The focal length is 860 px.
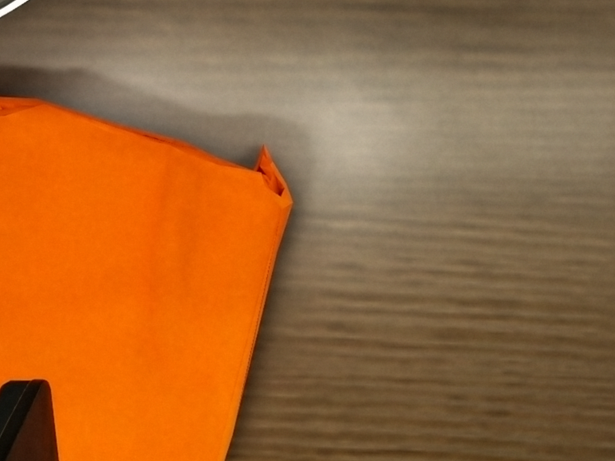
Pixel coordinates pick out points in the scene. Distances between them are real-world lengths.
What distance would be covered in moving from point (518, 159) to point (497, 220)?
0.017m

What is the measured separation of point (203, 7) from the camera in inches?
7.65

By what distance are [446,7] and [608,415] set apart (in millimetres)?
124

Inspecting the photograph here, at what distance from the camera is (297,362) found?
0.236 metres

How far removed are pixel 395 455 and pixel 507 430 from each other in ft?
0.105

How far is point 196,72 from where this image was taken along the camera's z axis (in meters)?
0.201

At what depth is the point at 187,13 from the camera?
0.639 ft

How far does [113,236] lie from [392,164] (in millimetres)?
69

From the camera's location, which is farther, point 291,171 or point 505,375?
point 505,375

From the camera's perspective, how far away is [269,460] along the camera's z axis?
25.0cm

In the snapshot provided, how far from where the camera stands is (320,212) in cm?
21.7

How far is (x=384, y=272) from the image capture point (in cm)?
22.4

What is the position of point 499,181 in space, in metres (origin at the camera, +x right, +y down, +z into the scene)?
(0.047, -0.012, 0.213)

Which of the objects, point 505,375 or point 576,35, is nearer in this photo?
point 576,35

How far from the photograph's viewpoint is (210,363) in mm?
213

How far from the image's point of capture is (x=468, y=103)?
20.5cm

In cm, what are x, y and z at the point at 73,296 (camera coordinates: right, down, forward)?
(-5.6, 1.6, 20.8)

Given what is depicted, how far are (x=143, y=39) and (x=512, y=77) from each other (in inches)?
3.41

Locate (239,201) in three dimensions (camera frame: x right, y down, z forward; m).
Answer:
(-0.015, -0.006, 0.192)

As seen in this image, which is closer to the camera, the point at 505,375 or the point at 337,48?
the point at 337,48

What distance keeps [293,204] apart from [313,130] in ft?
0.066
